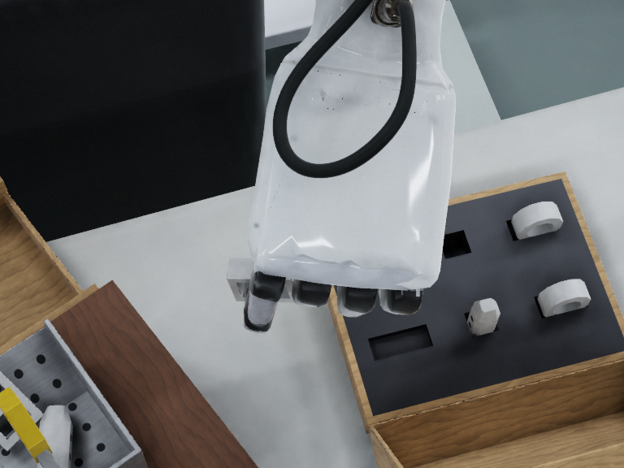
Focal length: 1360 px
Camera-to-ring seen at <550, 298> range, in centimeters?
72.8 centimetres
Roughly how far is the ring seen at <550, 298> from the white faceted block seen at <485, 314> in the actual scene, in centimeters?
4.0 centimetres
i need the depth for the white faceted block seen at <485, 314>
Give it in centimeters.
71.4 centimetres
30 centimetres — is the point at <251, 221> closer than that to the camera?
no
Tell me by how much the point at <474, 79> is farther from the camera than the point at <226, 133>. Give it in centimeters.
62.3 centimetres
